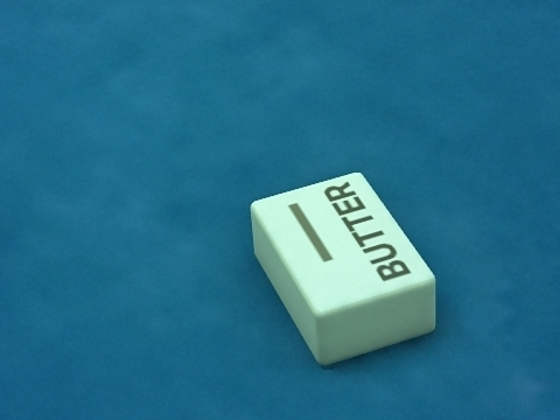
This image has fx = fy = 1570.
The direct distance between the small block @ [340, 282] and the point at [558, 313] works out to 47 mm.
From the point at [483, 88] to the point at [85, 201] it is 102 mm.
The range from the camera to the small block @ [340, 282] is 311 mm.
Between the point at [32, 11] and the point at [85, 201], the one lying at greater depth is the point at [32, 11].
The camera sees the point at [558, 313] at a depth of 323 mm.
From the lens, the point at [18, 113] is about 391 mm away.
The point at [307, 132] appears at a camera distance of 378 mm.
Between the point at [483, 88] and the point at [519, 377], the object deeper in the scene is the point at [483, 88].
